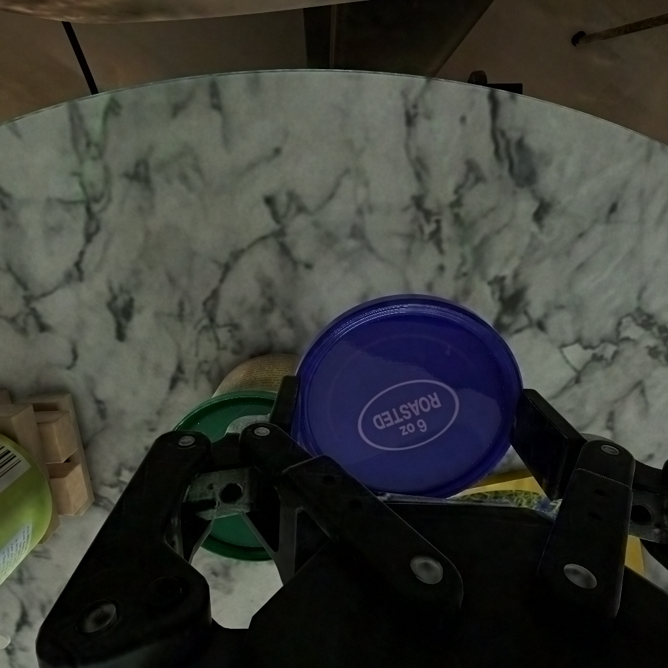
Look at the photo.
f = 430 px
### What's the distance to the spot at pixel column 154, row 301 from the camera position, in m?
0.243 meters

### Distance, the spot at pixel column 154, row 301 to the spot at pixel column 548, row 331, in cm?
22.9 centimeters

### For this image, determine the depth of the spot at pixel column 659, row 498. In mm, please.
108 millimeters

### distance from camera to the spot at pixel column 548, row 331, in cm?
25.3 centimeters

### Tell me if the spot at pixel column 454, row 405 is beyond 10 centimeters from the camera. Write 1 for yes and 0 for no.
1

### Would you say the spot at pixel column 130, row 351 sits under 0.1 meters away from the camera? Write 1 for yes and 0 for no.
0

